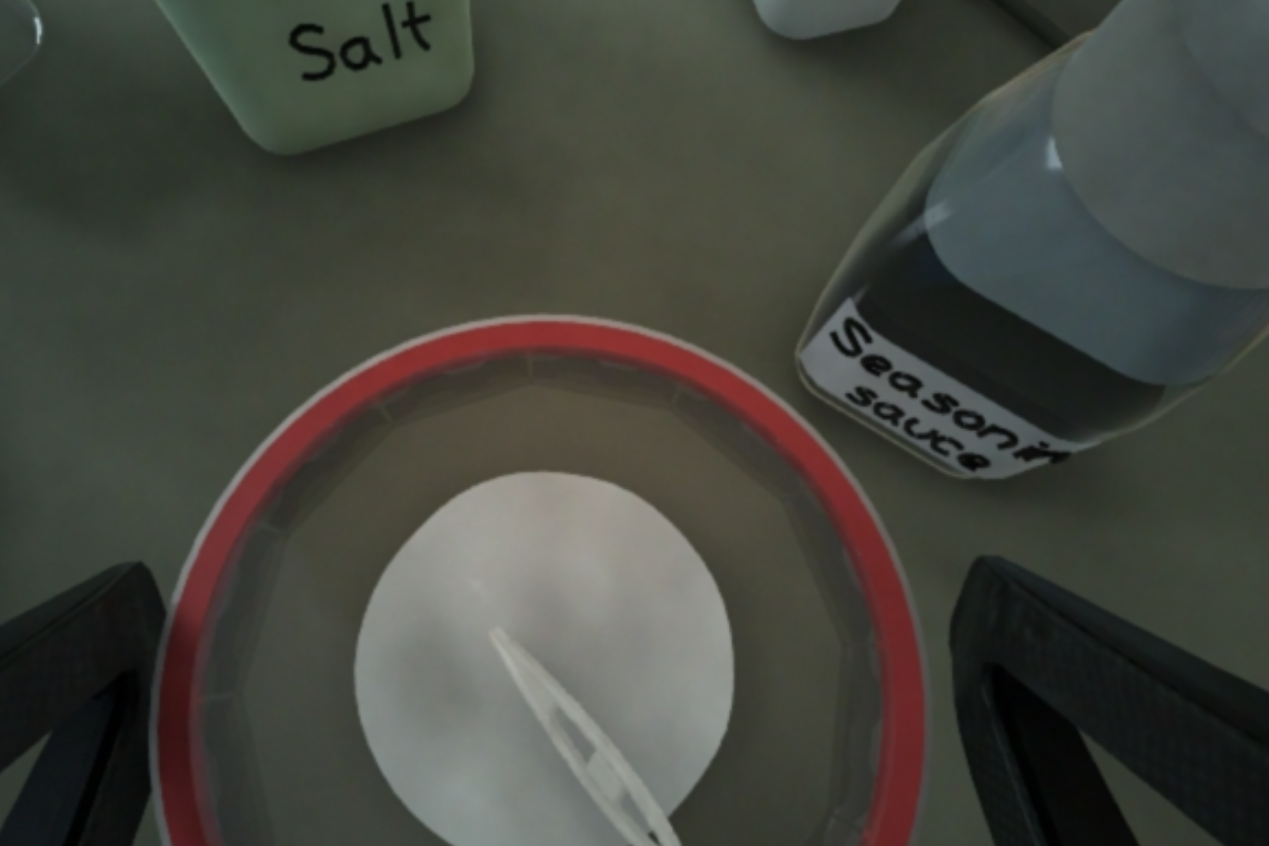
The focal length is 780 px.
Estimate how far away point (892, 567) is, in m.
0.090
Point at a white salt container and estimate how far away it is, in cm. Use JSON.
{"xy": [300, 12], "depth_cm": 16.0}
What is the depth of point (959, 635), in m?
0.097
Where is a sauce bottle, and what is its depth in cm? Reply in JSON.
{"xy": [981, 381], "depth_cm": 14.1}
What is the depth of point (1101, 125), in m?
0.096
